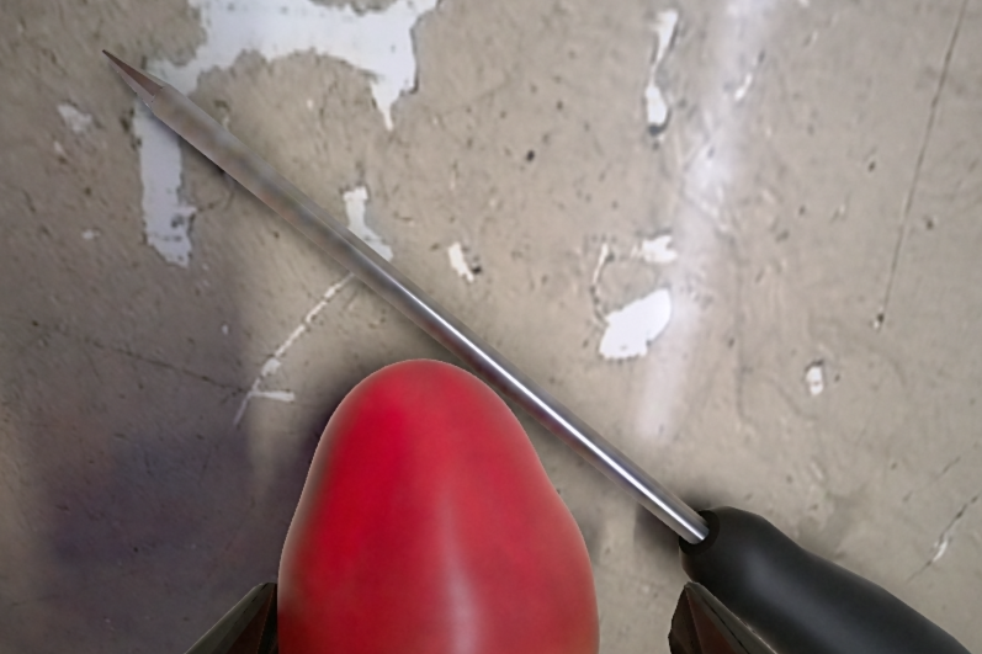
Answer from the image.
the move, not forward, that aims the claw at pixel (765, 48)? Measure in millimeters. Pointing the fingers straight at pixel (765, 48) calls for a shift of 50 millimetres to the right and 98 millimetres up.
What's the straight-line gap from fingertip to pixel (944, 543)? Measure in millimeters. Right now, pixel (944, 543) is 120 millimetres from the gripper tips.
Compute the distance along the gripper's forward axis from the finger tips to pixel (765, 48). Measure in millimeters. Along the gripper's pointing direction, pixel (765, 48) lies ahead of the fingertips by 41 millimetres.
